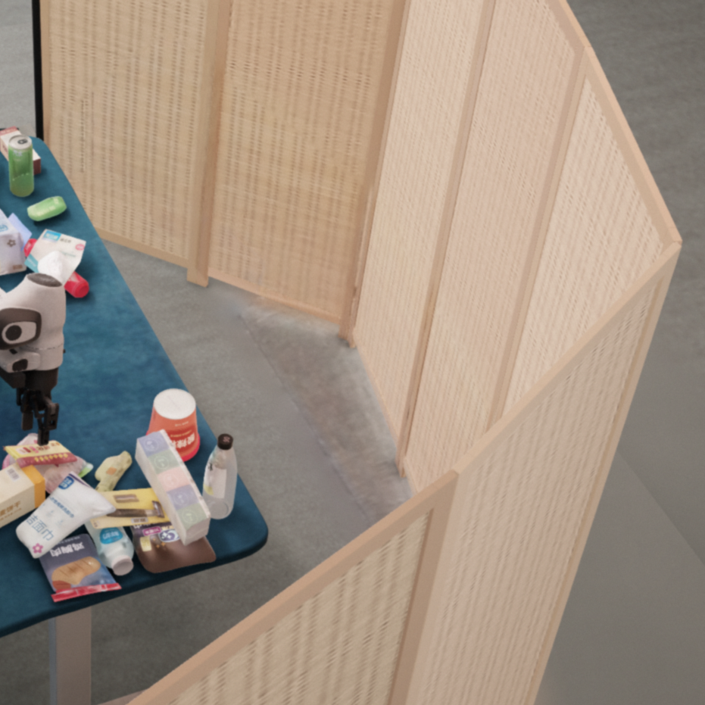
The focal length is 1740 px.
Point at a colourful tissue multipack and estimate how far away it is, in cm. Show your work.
Location: (149, 450)
Edge pixels: (156, 495), (190, 476)
Apparent span = √((190 − 156)² + (495 − 476)²) = 39 px
Physical span ≈ 7.9 cm
Depth = focal length × physical span / apparent span = 1740 × 7.9 / 39 = 352.5 cm
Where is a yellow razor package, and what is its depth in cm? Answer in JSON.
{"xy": [133, 513], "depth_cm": 340.1}
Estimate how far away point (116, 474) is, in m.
3.547
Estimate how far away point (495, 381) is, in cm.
382.0
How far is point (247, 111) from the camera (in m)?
4.620
